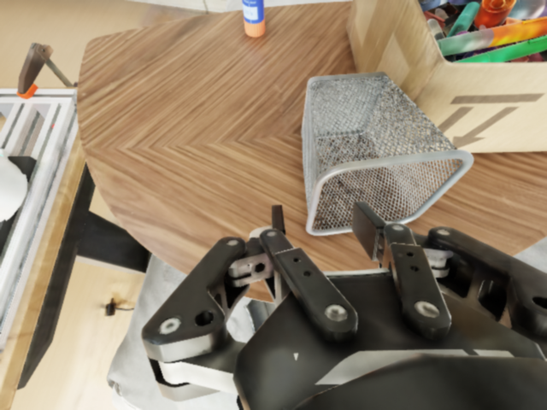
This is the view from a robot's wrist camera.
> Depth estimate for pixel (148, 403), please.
~24.6 in
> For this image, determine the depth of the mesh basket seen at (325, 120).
~6.8 in
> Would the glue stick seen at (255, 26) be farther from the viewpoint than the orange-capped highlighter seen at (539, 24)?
yep
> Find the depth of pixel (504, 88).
~7.0 in
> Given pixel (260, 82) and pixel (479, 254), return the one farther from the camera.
pixel (260, 82)
